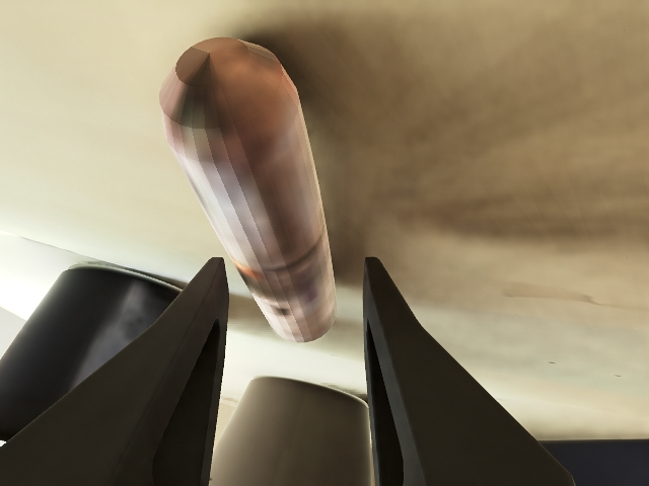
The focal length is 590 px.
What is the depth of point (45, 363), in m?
0.221
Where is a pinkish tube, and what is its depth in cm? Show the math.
Location: (270, 232)
Edges: (207, 217), (314, 161)
Span in pixels = sqrt((314 - 207)^2 + (217 - 161)^2) = 121 px
Physical span ≈ 2.2 cm
Depth = focal length * physical span / span in pixels = 590 * 2.2 / 121 = 10.7 cm
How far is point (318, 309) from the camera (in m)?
0.162
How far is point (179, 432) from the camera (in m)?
0.127
